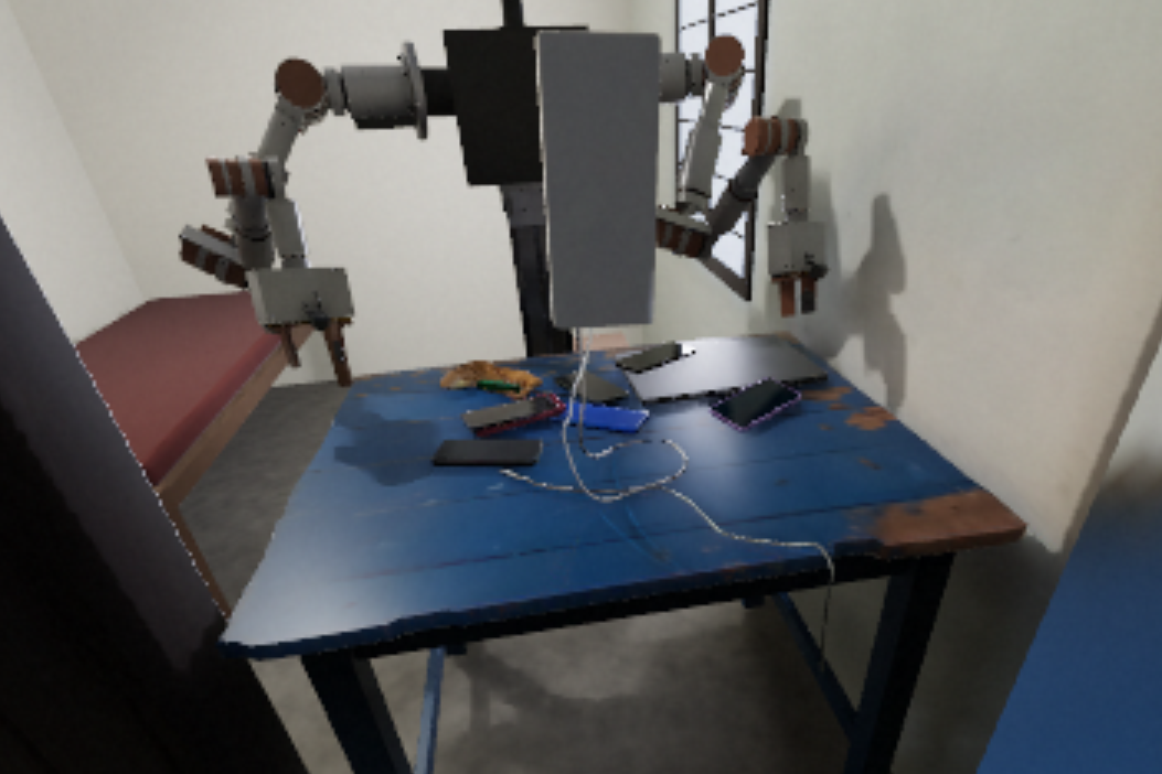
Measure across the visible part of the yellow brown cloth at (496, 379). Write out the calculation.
Physical size ≈ 18.2 cm
Edge pixels: (450, 372), (539, 386)
Apparent size = √((539 − 450)² + (386 − 372)²) = 90 px
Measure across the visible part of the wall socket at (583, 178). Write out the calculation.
Physical size ≈ 8.8 cm
Edge pixels: (543, 178), (657, 178)
Apparent size = 657 − 543 = 114 px
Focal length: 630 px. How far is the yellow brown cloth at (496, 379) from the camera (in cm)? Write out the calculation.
Depth = focal length × physical size ÷ apparent size = 630 × 18.2 ÷ 90 = 127.4 cm
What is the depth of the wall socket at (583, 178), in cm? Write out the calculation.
Depth = focal length × physical size ÷ apparent size = 630 × 8.8 ÷ 114 = 48.6 cm
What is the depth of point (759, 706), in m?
1.49
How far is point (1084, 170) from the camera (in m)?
0.70
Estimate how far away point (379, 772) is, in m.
0.90
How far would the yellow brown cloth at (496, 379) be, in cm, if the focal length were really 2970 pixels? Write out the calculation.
Depth = focal length × physical size ÷ apparent size = 2970 × 18.2 ÷ 90 = 600.6 cm
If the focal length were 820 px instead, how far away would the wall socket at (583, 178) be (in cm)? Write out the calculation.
Depth = focal length × physical size ÷ apparent size = 820 × 8.8 ÷ 114 = 63.3 cm
